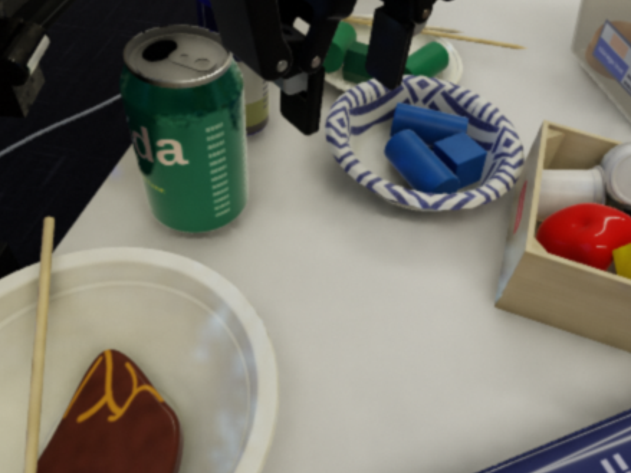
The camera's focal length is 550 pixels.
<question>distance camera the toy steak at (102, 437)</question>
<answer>265 mm</answer>
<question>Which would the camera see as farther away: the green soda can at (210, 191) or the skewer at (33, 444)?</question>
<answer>the green soda can</answer>
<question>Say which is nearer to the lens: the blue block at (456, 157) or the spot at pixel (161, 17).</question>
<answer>the blue block at (456, 157)</answer>
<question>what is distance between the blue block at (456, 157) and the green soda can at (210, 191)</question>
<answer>175 mm</answer>
